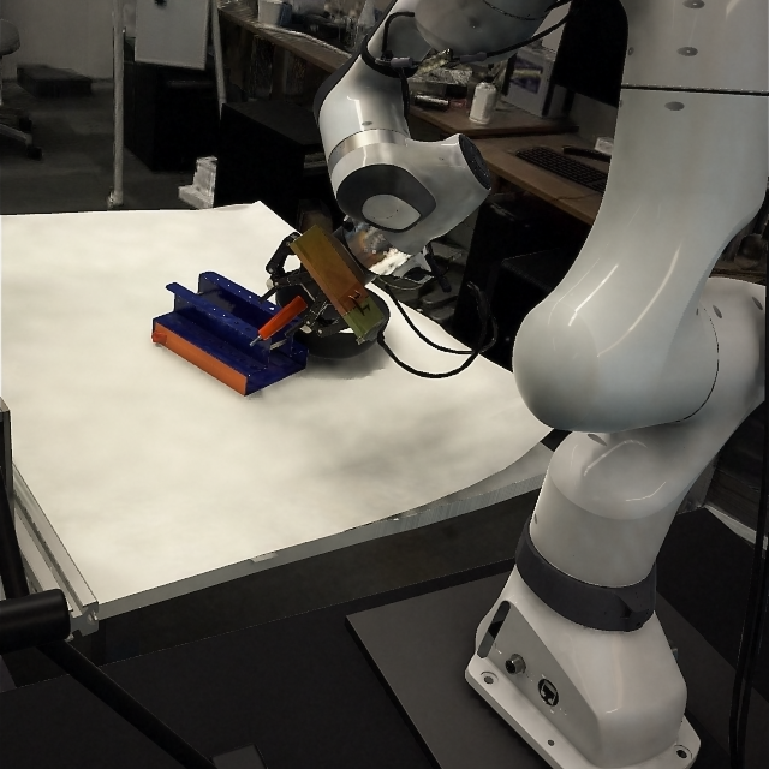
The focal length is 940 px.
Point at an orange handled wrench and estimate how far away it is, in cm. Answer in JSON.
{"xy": [279, 320], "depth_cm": 121.9}
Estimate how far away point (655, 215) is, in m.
0.647
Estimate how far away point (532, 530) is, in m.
0.813
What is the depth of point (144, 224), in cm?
166.0
